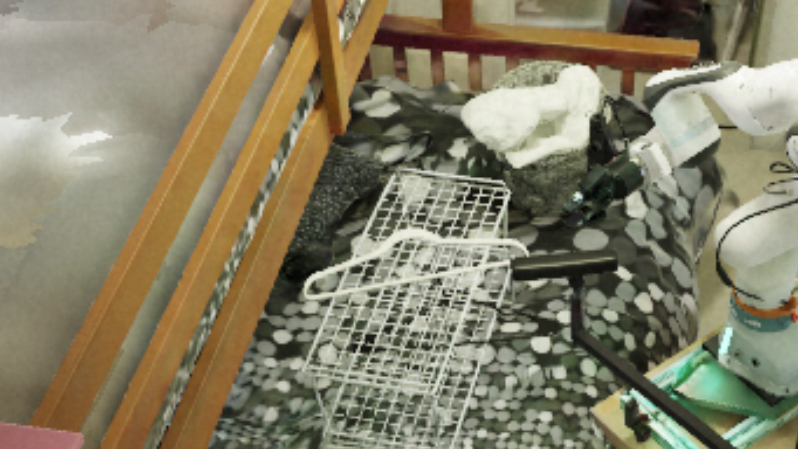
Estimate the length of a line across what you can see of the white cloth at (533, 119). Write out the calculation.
Physical size ≈ 28.1 cm
Edge pixels: (477, 139), (598, 98)
Size in pixels = sqrt((598 - 477)^2 + (139 - 98)^2) = 128 px
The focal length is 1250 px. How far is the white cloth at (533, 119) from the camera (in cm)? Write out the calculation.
Distance = focal length * physical size / size in pixels = 1250 * 28.1 / 128 = 274.4 cm
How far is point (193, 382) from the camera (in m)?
1.679
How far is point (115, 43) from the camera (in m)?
1.872
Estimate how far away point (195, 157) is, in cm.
154.9
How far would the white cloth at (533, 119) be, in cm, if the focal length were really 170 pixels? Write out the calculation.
Distance = focal length * physical size / size in pixels = 170 * 28.1 / 128 = 37.3 cm
